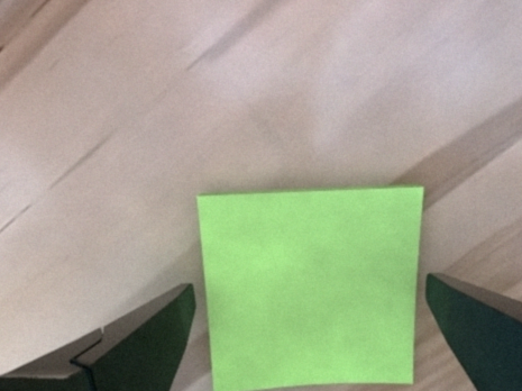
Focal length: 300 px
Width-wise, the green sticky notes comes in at 2.9 inches.
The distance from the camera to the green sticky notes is 4.2 inches.
